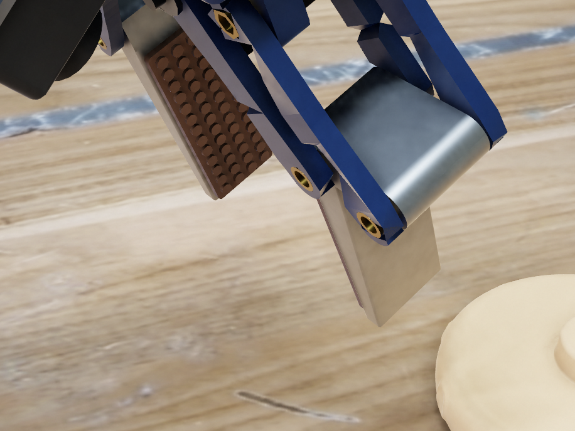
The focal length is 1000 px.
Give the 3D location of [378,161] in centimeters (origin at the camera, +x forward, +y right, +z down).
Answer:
(17.9, 1.6, -1.0)

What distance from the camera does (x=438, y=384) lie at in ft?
0.946

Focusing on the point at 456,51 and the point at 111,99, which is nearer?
the point at 456,51

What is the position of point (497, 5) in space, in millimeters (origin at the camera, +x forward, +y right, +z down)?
(546, 115, -115)

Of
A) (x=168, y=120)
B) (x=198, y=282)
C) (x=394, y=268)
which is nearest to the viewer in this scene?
(x=394, y=268)

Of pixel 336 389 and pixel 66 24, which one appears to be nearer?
pixel 66 24

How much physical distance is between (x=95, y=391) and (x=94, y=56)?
23.5 cm

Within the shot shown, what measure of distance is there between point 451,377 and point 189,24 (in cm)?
14.8

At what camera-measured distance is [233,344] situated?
319 mm

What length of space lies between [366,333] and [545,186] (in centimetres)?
11.7

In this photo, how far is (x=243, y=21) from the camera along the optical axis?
0.159 metres

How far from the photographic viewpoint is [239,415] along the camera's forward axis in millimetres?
293

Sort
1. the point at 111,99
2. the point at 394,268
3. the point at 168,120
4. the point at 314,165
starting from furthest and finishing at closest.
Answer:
the point at 111,99 > the point at 168,120 > the point at 394,268 > the point at 314,165

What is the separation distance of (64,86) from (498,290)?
24.3 centimetres

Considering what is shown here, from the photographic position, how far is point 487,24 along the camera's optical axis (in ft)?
1.723

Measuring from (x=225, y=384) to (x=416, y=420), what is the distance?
2.31 inches

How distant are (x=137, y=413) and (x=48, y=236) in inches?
3.90

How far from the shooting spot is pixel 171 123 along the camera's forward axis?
0.255m

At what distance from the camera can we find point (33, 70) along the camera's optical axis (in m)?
0.168

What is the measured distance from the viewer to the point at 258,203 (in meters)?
0.386

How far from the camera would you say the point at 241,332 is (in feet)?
1.063

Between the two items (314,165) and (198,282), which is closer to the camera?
(314,165)

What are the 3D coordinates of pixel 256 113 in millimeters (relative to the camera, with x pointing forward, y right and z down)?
(183, -6, -19)
